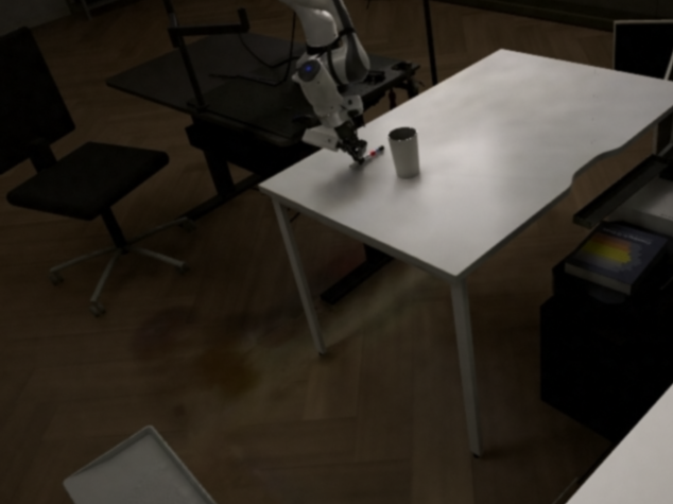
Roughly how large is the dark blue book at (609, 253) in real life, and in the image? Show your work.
Real size: about 20.9 cm
Edges: (580, 243), (652, 269)
Apparent size = sqrt((652 - 580)^2 + (269 - 243)^2) = 77 px
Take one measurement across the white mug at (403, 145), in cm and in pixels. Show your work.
Real size: about 15.0 cm
Edges: (401, 127), (407, 179)
Apparent size = sqrt((407 - 401)^2 + (179 - 127)^2) = 52 px
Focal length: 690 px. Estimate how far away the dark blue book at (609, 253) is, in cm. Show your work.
Depth = focal length * real size / apparent size = 690 * 20.9 / 77 = 187.3 cm
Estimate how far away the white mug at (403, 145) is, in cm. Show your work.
Depth = focal length * real size / apparent size = 690 * 15.0 / 52 = 199.0 cm
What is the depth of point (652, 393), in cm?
216.0
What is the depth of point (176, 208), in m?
3.514
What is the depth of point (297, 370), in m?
2.489
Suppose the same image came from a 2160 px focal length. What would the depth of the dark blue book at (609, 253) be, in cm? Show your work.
Depth = focal length * real size / apparent size = 2160 * 20.9 / 77 = 586.3 cm
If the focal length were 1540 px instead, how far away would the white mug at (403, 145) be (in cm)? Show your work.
Depth = focal length * real size / apparent size = 1540 * 15.0 / 52 = 444.2 cm
